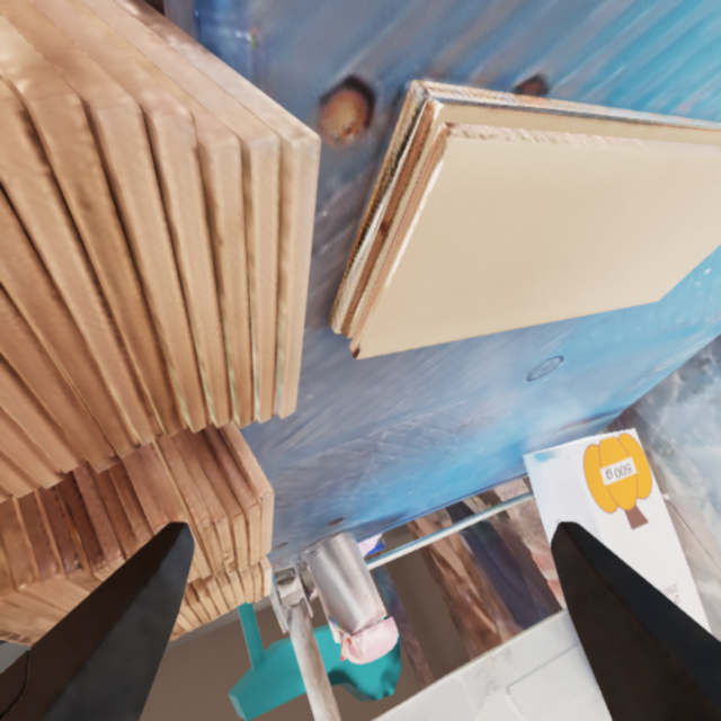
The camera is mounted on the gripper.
Question: For my lab report, what is the width of the steel thermos at (355, 603)? Use centimetres. No need to be exact. Tell me briefly.
Answer: Something like 7 centimetres.

Question: What depth does the camera see the thin rectangular panel at (691, 135) at? Use centimetres. No need to be exact. Tell me briefly.
Answer: 20 centimetres from the camera.

Question: Which one is more distant from the lens: the steel thermos at (355, 603) or the tan wooden strip at (198, 273)? Tell me briefly.
Answer: I think the steel thermos.

